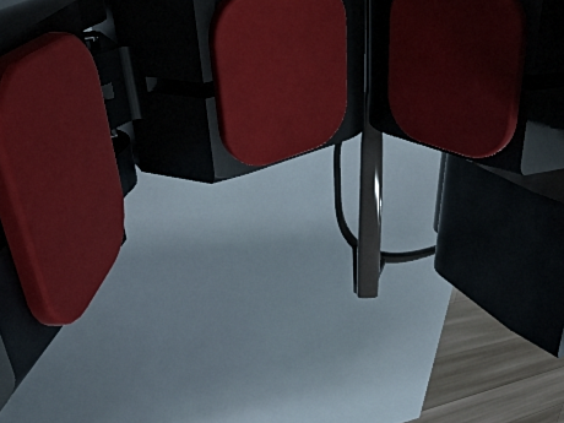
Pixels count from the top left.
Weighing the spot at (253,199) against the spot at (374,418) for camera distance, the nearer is the spot at (253,199).
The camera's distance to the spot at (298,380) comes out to 460 mm.
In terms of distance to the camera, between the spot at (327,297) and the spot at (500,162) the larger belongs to the spot at (327,297).
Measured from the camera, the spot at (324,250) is 424 mm away.
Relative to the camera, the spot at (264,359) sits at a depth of 435 mm.
